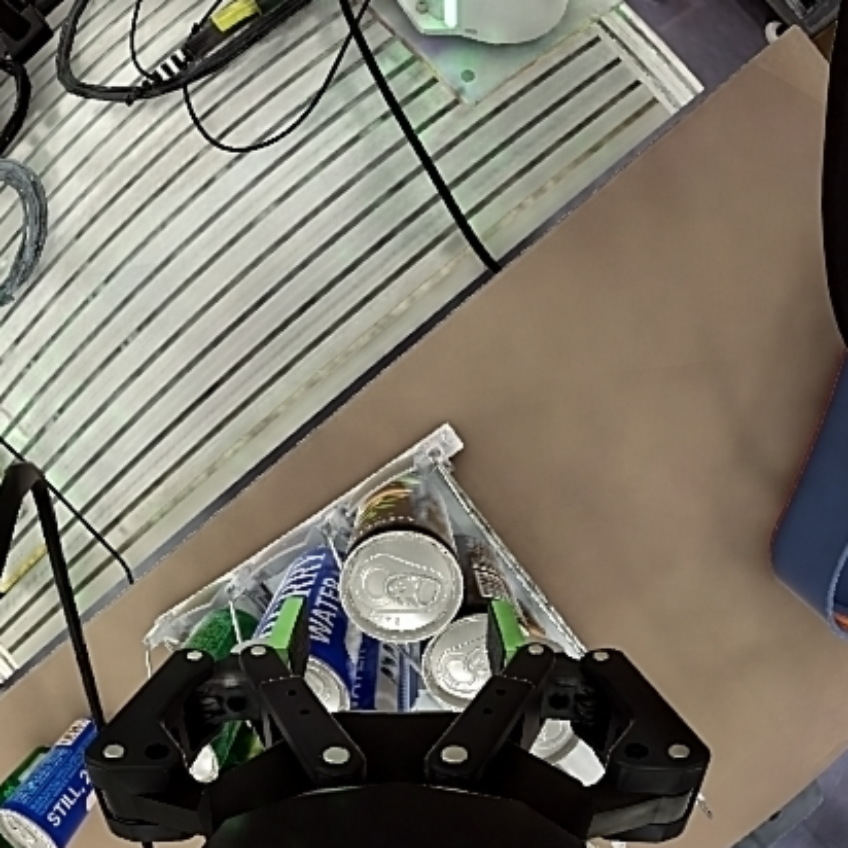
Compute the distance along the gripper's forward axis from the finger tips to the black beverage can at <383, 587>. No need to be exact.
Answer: 1 inch
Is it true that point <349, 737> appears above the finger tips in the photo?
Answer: no
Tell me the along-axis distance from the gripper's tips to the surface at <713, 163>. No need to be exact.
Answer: 6 inches
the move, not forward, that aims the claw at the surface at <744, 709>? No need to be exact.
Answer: right: 11 inches, then down: 8 inches
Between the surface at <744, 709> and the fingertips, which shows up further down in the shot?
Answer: the surface at <744, 709>
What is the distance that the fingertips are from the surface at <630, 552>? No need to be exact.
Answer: 9 inches
